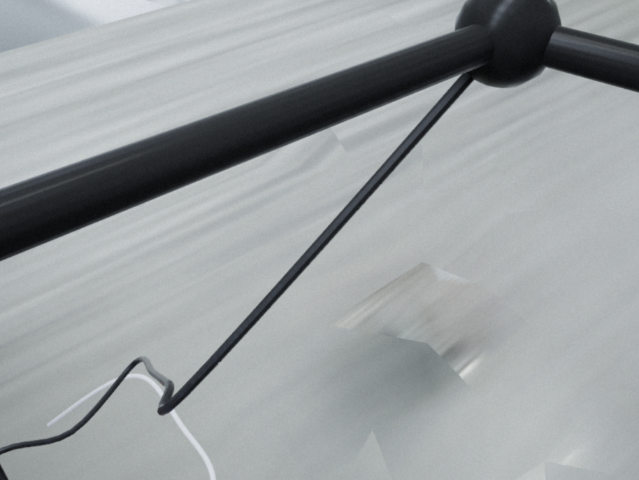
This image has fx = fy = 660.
the spot at pixel (241,429) depth from viewpoint (feet):
4.6
3D dist the spot at pixel (241,429) to the spot at pixel (431,427) (feet):
1.4
the spot at pixel (98,350) observed depth (feet):
4.9
range to the spot at pixel (550,441) (feet):
4.8
